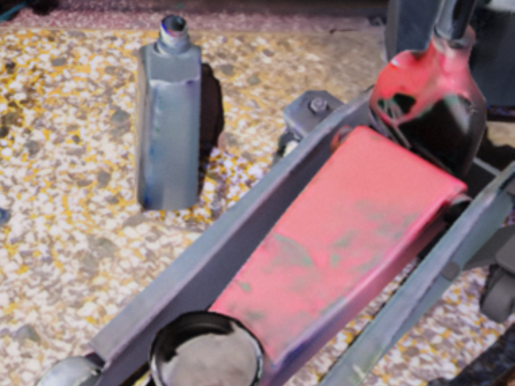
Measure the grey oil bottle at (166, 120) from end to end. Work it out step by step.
Actual size ≈ 21.3 cm
Edge pixels: (164, 210), (170, 14)
Size in pixels = √((170 - 164)² + (210 - 14)²) = 196 px
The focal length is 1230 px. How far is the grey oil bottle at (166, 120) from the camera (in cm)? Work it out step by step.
Distance from the camera = focal length × actual size / size in pixels = 1230 × 21.3 / 196 = 133.7 cm
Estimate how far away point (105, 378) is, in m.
1.173
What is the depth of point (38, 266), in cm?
133.3
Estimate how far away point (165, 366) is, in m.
1.127
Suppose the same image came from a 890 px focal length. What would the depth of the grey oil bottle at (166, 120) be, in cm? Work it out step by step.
Distance from the camera = focal length × actual size / size in pixels = 890 × 21.3 / 196 = 96.7 cm
